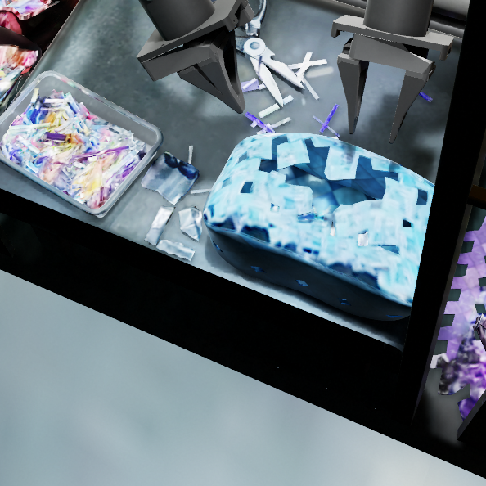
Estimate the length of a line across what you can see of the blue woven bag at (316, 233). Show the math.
Actual size ≈ 15.7 cm
Endpoints: (295, 289), (350, 144)
Size in pixels = √((350 - 295)² + (289 - 144)²) = 155 px
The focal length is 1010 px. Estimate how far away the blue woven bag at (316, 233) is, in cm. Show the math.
Distance = focal length · actual size / size in pixels = 1010 · 15.7 / 155 = 102.3 cm
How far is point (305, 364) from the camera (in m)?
1.194
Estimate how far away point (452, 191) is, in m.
0.691
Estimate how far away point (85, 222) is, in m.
1.089
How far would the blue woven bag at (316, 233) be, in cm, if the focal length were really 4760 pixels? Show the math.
Distance = focal length · actual size / size in pixels = 4760 · 15.7 / 155 = 482.1 cm
